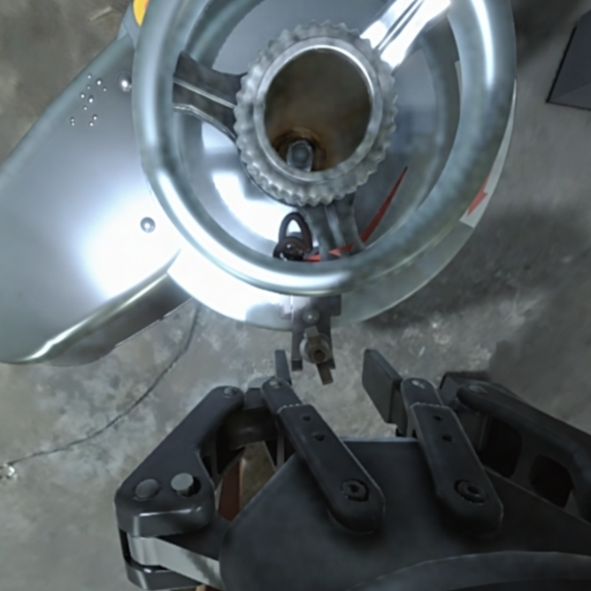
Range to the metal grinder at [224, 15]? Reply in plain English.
Maybe 0.157 m.

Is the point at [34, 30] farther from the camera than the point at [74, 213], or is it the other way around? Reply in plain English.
Probably the point at [34, 30].

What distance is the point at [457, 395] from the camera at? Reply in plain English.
Looks like 0.123 m.

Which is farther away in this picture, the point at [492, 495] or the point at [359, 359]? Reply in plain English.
The point at [359, 359] is deeper.

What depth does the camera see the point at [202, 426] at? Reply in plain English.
Somewhere near 0.091 m.

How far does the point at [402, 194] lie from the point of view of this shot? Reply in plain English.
The point at [402, 194] sits about 0.184 m away.

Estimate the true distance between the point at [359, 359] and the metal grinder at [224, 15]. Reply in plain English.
Best guess: 0.606 m.

